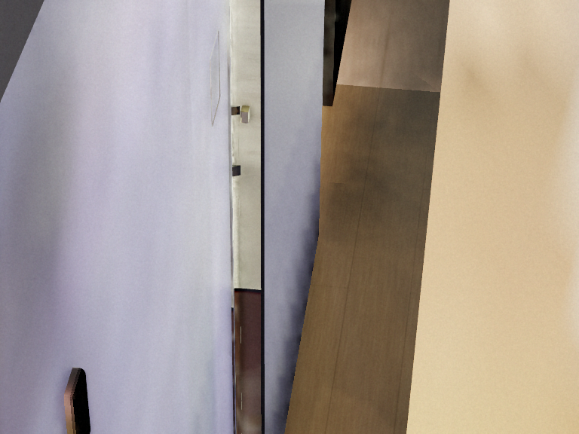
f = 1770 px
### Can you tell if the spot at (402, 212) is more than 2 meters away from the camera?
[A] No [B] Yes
[B]

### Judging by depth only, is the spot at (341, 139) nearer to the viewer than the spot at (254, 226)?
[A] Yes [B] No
[B]

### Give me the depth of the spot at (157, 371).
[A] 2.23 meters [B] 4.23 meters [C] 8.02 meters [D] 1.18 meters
[A]

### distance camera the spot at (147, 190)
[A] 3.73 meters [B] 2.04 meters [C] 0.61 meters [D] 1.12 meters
[B]

